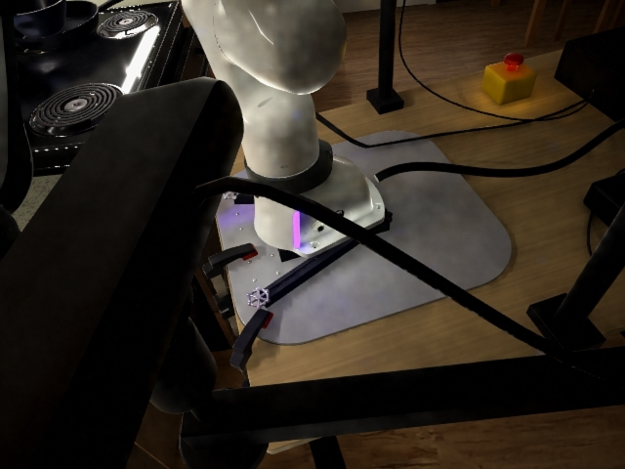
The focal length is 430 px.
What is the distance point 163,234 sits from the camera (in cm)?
11.6

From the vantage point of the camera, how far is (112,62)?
1.142 meters

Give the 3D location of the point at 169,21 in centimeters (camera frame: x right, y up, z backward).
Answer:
(-42.0, 62.7, -127.5)

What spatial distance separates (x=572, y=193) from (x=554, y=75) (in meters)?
0.406

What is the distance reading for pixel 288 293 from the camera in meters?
0.687

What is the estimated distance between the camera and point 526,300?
643mm

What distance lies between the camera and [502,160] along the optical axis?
2.783ft

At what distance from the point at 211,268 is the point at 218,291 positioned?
2.80 inches

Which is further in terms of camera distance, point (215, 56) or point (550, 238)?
point (550, 238)

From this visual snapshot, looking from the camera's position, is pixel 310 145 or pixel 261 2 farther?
pixel 310 145

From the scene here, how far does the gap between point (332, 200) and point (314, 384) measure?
47.5cm

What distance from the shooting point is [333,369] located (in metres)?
0.603

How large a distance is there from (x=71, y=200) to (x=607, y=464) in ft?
5.163

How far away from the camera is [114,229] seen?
0.111 metres

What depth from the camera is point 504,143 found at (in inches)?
34.73

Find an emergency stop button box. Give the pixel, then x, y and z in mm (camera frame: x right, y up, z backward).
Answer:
(506, 75), at (418, 342, -935)

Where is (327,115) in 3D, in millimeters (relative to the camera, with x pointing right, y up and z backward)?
(35, 276, -1010)
